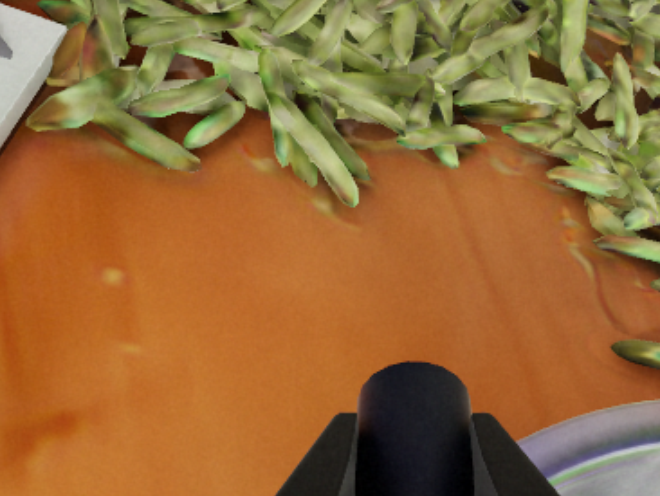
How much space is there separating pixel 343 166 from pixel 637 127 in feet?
0.42

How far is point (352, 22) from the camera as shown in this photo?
326 millimetres

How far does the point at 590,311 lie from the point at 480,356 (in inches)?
2.00

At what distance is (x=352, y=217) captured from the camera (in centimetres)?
30.3

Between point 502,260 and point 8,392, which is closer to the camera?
point 8,392

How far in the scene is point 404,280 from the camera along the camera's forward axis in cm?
29.1

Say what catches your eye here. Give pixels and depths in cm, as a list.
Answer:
- green pod (206,127): 30.8 cm
- dark blue scraper (399,446): 10.3 cm

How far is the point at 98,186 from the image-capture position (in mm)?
299

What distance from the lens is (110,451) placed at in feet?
0.82

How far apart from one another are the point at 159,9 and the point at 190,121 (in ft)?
0.17

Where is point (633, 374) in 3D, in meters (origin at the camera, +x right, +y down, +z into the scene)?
(0.115, 0.047, 0.279)

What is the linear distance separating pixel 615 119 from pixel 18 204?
234mm

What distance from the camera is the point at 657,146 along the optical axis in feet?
1.07

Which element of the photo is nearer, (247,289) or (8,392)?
(8,392)

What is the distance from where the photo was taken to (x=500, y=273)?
0.973ft

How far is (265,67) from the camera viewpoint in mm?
313

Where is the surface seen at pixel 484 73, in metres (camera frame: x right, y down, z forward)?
(0.066, -0.073, 0.332)
